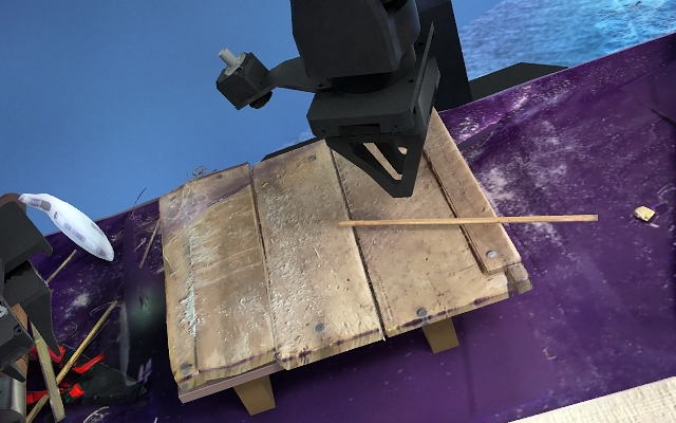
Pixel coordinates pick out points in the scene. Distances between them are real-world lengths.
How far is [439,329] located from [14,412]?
1.095 feet

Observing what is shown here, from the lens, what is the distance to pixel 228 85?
1.745 ft

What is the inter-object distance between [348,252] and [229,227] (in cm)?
11.0

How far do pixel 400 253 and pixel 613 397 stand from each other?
17.2 cm

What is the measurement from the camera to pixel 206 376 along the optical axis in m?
0.550

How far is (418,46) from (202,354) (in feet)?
0.831

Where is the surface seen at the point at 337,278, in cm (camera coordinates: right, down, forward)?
(0.0, 4.8, 57.9)

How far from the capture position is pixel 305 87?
1.670 feet

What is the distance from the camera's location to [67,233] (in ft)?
2.451

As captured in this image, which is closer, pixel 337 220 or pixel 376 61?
pixel 376 61

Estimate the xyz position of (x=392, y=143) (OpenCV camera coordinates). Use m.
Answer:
(0.039, -0.048, 0.573)

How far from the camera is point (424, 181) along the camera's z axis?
2.092ft

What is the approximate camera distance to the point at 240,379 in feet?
1.829

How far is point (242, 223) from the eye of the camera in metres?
0.654

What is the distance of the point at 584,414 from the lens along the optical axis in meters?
0.520

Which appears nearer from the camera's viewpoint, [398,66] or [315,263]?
[398,66]

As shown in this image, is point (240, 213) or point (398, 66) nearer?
point (398, 66)

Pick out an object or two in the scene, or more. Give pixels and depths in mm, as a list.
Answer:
- thin tan wooden stick (557,219): 560 mm
- flat bamboo strip (59,414): 637 mm
- bamboo stick (61,376): 674 mm
- red handled pliers (100,390): 651 mm
